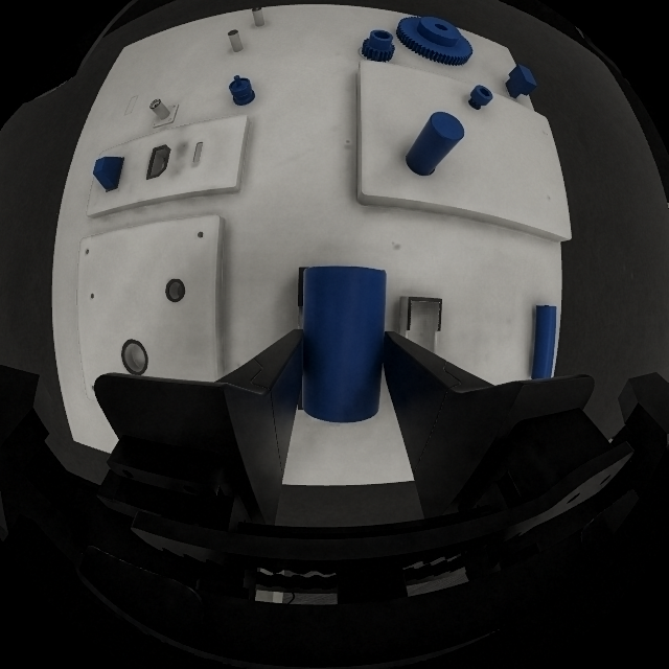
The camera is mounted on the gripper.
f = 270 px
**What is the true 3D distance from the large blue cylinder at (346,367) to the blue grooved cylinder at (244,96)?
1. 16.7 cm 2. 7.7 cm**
1

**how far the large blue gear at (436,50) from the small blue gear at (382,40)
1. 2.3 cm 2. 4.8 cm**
2

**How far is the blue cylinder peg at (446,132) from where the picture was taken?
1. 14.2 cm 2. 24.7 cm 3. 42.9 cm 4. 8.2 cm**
4

